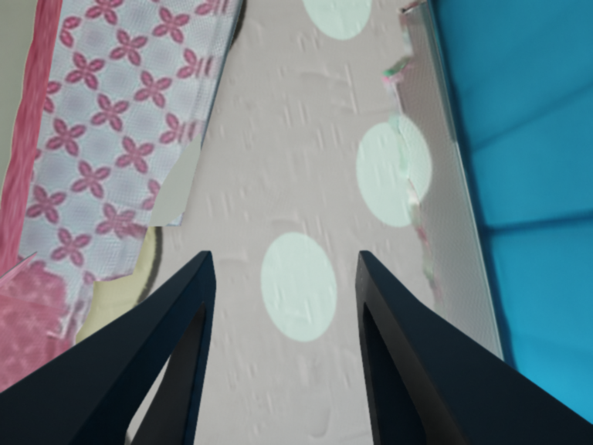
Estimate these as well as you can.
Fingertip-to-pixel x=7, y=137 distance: 191 mm.
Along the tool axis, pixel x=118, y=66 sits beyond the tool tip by 148 mm.
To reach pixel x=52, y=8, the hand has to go left.
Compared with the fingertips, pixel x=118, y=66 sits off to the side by 96 mm left.
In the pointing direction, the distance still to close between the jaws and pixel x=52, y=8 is 147 mm.
